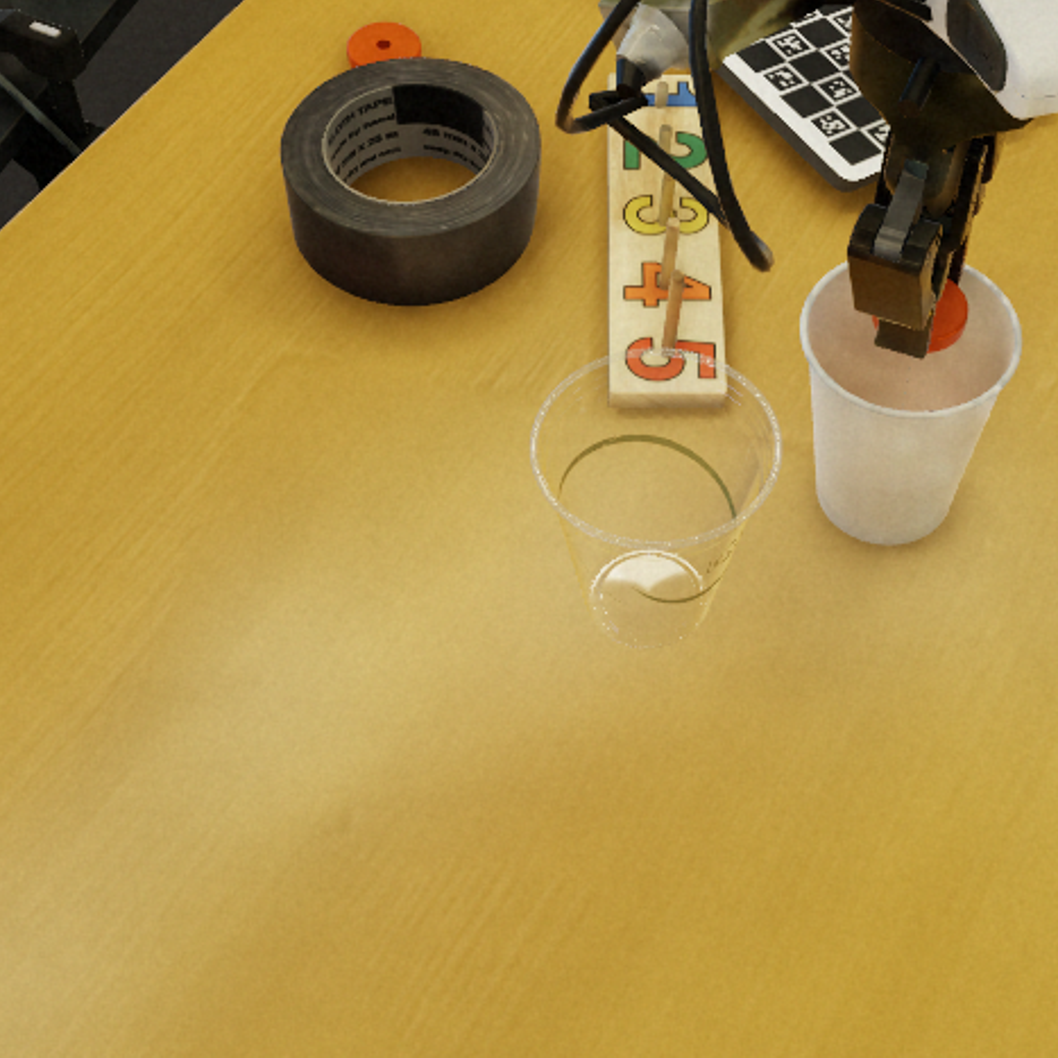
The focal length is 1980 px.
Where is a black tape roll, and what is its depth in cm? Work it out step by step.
Position in the image: (490, 128)
Edges: (283, 181), (538, 181)
Size in pixels = 538 - 283 = 255 px
Physical size ≈ 11.5 cm
Depth = focal length × physical size / size in pixels = 1980 × 11.5 / 255 = 89.3 cm
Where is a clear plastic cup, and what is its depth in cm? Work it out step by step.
Position in the image: (621, 497)
Edges: (582, 589), (705, 355)
Size in pixels = √((705 - 582)² + (589 - 355)²) = 264 px
Physical size ≈ 10.5 cm
Depth = focal length × physical size / size in pixels = 1980 × 10.5 / 264 = 78.8 cm
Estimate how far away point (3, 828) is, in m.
0.748
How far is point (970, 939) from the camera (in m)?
0.748
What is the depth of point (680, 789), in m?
0.778
